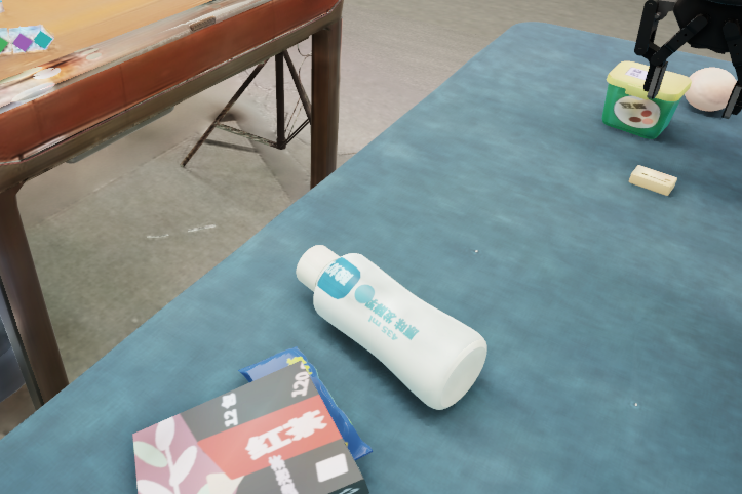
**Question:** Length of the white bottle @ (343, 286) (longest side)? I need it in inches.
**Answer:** I'd guess 5.7 inches.

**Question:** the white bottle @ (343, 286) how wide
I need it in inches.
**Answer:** About 2.2 inches across.

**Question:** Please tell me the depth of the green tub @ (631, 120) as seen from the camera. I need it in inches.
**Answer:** About 33.1 inches.

